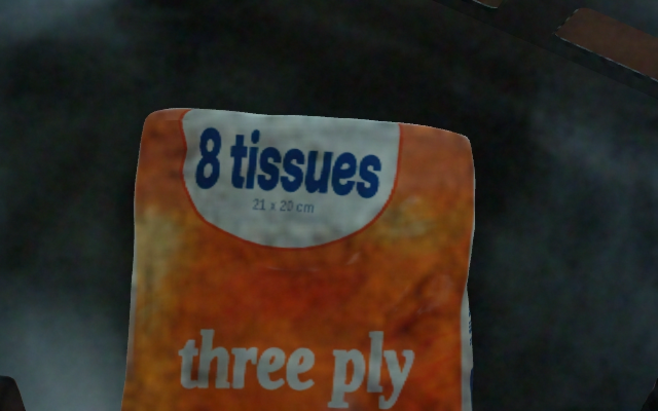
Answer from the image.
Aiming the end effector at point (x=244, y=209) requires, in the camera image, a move up.
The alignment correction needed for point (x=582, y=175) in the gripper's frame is 4.8cm to the right and 1.2cm up.
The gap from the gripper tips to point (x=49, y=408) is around 6.7cm.
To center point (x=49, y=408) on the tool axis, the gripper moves 5.3cm to the left and 2.7cm down.
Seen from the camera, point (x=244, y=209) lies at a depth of 10.8cm.
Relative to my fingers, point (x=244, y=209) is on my left.
